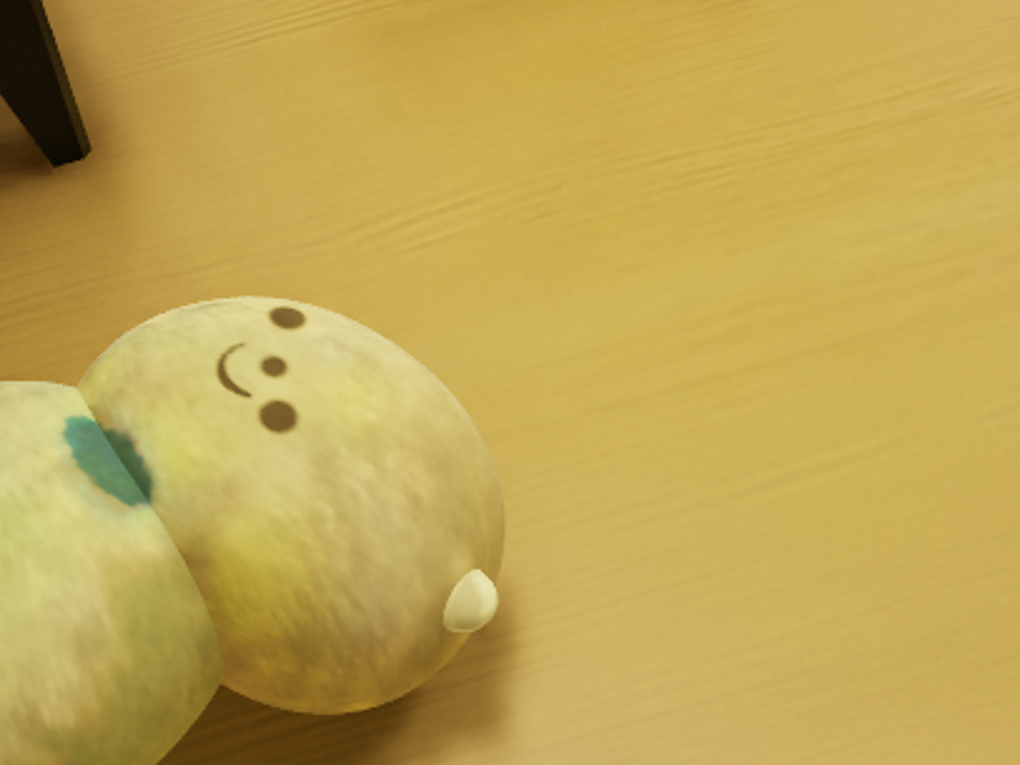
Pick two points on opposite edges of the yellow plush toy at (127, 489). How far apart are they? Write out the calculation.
Actual size ≈ 10.4 cm
Endpoints: (90, 367), (198, 714)
Size in the image = √((198 − 90)² + (714 − 367)²) = 363 px
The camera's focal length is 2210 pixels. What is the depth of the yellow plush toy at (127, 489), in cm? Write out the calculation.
Distance = focal length × actual size / size in the image = 2210 × 10.4 / 363 = 63.3 cm
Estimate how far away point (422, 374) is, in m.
0.638
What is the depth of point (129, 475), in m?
0.608
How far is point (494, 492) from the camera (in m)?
0.632
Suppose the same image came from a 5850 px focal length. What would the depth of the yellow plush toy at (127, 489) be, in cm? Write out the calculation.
Distance = focal length × actual size / size in the image = 5850 × 10.4 / 363 = 167.6 cm
